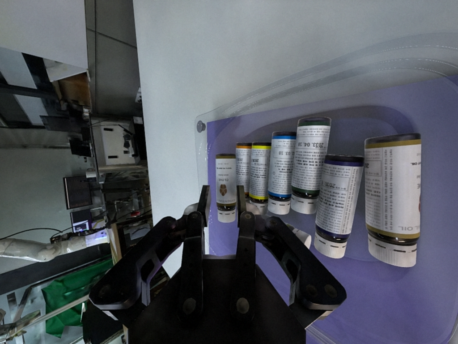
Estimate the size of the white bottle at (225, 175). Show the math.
Real span ≈ 6.3 cm
Endpoints: (225, 153), (225, 210)
Span in the image = 210 - 153 = 57 px
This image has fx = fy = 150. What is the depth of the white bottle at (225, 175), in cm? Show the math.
Distance from the camera = focal length × real span / span in the image = 150 × 6.3 / 57 = 16.6 cm
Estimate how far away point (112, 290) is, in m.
0.080
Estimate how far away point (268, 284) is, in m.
0.085
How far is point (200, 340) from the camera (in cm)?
6.6
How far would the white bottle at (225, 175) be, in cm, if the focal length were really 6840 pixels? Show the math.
Distance from the camera = focal length × real span / span in the image = 6840 × 6.3 / 57 = 756.0 cm
